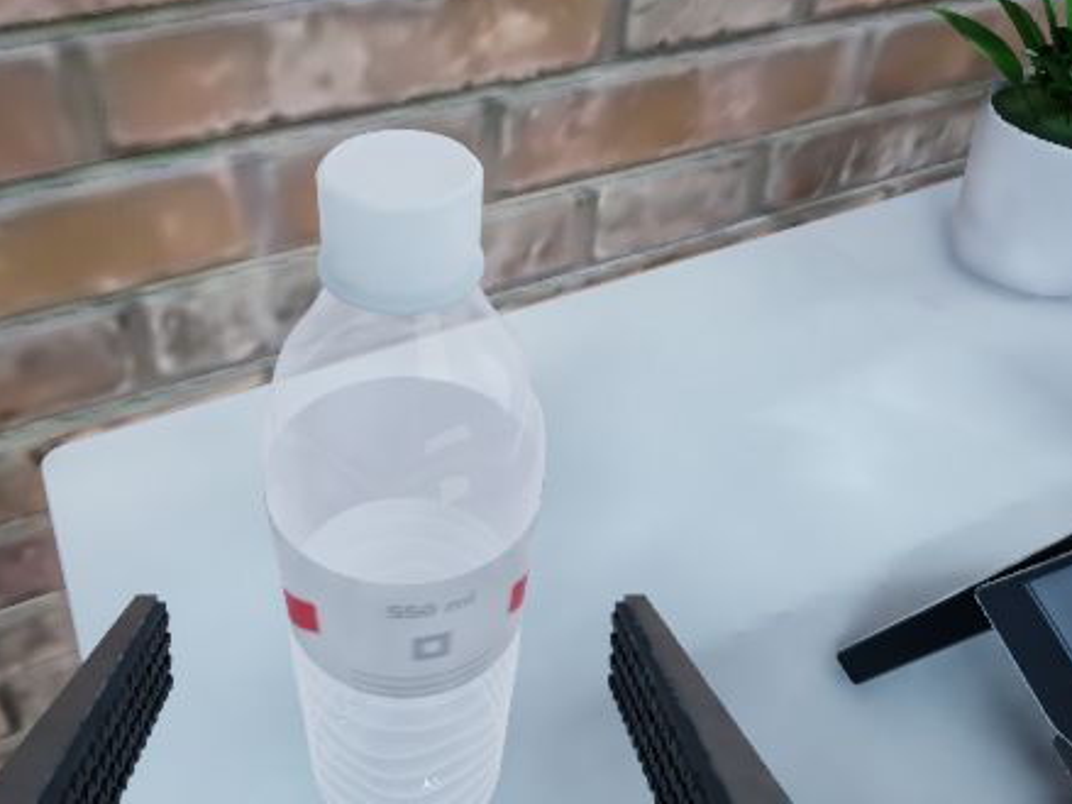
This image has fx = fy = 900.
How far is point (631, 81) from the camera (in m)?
0.46
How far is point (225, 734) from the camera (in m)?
0.32
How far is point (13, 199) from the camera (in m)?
0.36
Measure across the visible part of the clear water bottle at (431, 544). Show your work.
Physical span ≈ 5.9 cm
Endpoints: (273, 544), (531, 544)
Span in pixels = 531 - 273 = 258 px
